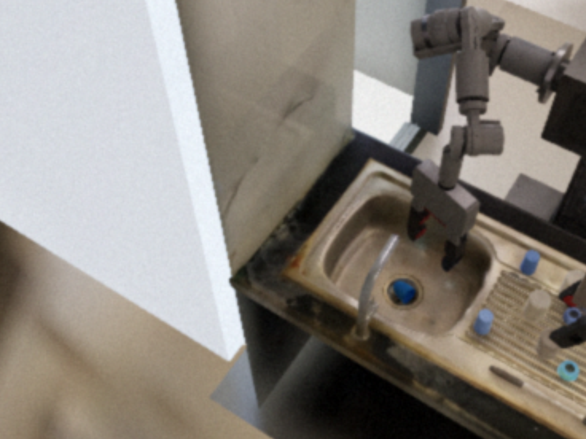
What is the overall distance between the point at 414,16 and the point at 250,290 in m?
1.68

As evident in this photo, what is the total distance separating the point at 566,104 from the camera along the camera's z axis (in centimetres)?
193.4

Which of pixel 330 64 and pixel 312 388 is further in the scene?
pixel 312 388

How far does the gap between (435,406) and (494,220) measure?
1.825 ft

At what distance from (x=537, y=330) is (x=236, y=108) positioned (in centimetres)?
95.3

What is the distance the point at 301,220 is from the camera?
7.176 ft

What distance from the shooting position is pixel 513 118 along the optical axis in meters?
3.54

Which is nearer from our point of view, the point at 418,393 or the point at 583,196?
the point at 418,393

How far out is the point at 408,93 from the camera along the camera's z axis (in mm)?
3632

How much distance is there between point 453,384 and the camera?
1911mm

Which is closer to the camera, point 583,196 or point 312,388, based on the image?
point 583,196

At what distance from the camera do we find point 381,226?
2373mm

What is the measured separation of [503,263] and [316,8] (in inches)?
33.33

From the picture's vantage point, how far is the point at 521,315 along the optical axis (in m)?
2.02

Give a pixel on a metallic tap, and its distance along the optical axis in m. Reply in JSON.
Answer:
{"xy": [370, 309], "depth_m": 1.952}

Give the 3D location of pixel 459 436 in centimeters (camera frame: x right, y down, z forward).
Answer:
(57.4, 74.9, 275.1)

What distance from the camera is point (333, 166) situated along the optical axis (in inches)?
90.07

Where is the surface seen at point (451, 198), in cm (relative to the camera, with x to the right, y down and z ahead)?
(36.5, -4.9, 182.9)
